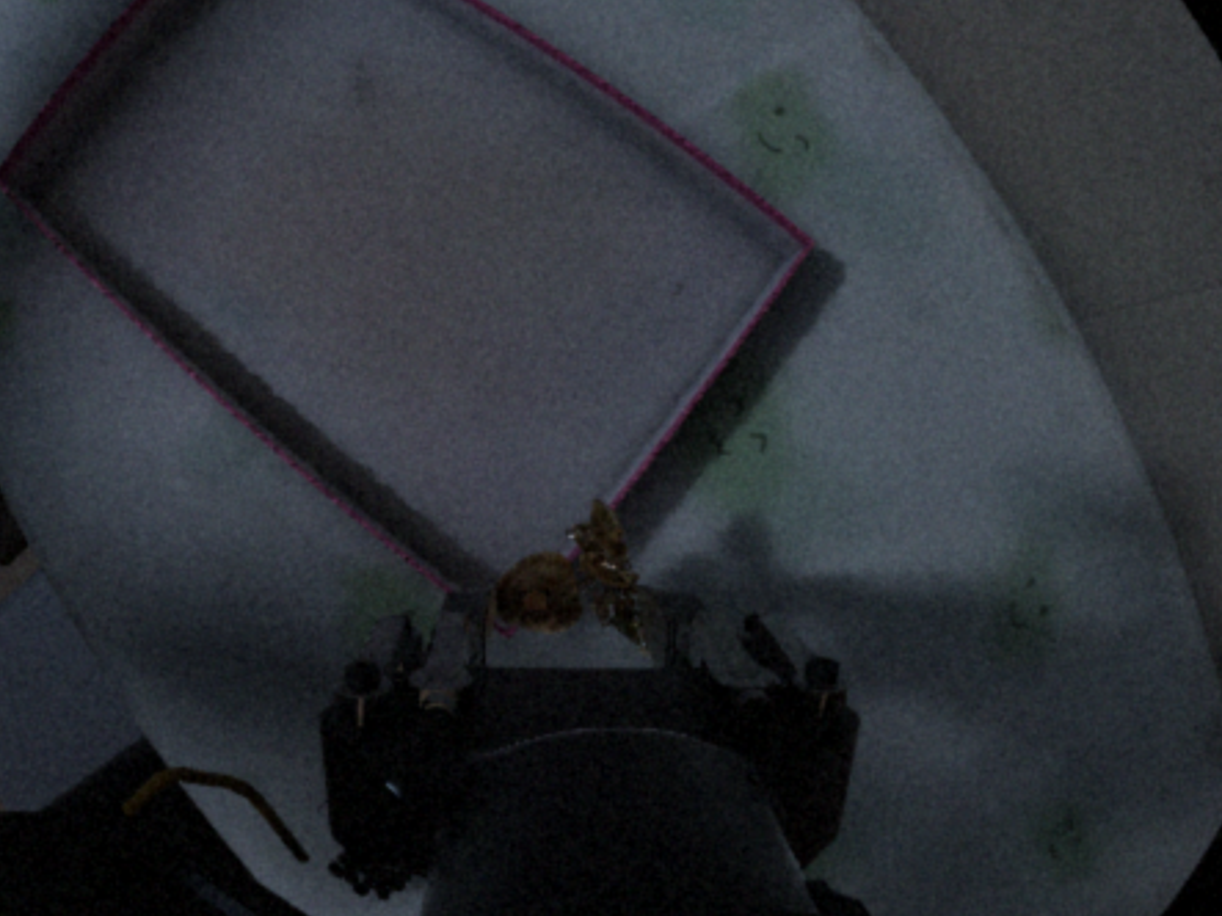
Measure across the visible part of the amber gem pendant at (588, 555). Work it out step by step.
True size ≈ 4.0 cm
Endpoints: (572, 626), (601, 502)
Size in the image = √((601 - 572)² + (626 - 502)²) = 127 px
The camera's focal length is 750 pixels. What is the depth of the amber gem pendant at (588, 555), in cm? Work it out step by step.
Depth = focal length · true size / size in the image = 750 · 4.0 / 127 = 23.6 cm
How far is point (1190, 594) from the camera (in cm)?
30.8
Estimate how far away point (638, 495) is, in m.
0.303
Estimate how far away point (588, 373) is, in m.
0.300
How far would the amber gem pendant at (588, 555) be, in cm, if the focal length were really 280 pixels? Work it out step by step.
Depth = focal length · true size / size in the image = 280 · 4.0 / 127 = 8.8 cm
